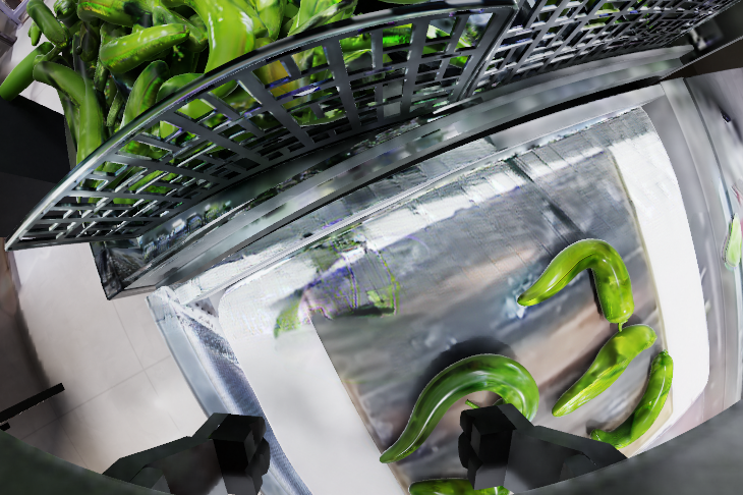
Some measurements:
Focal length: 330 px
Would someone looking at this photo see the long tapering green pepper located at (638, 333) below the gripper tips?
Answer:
No.
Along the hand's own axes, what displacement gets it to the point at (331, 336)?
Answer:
Move 29 millimetres left, 23 millimetres down and 211 millimetres forward.
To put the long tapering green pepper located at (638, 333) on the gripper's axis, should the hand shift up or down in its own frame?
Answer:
The gripper should go down.
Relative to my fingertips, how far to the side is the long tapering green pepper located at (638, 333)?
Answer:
I'd say 301 millimetres right.
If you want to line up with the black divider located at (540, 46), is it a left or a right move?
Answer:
Right, no doubt.
